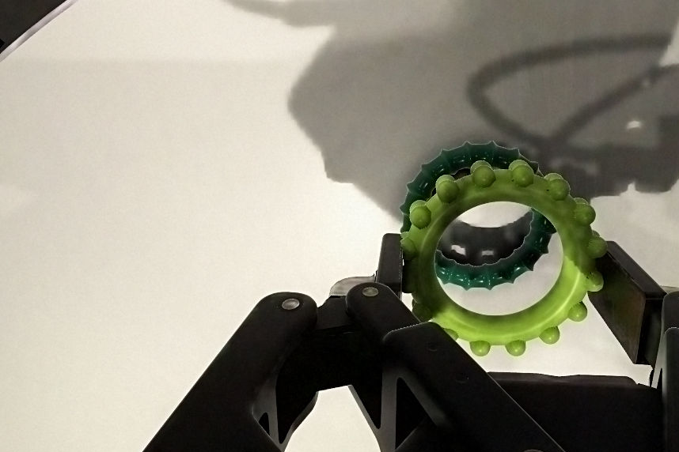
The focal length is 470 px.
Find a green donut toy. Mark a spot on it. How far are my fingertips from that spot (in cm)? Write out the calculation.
Where the fingertips would meet: pixel (492, 249), depth ≈ 16.7 cm
Green donut toy: pixel (524, 182), depth ≈ 14.2 cm
Forward = object depth - fingertip depth = 14.2 - 16.7 = -2.5 cm
Right of the fingertips ≈ 0.5 cm
Down from the fingertips ≈ -2.5 cm
Distance = sqrt(forward^2 + right^2 + down^2) = sqrt((-2.5)^2 + 0.5^2 + (-2.5)^2) = 3.6 cm
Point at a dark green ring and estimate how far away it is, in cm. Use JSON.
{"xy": [536, 246], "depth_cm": 18.8}
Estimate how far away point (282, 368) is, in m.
0.11
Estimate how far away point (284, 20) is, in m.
0.18
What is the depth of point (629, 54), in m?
0.18
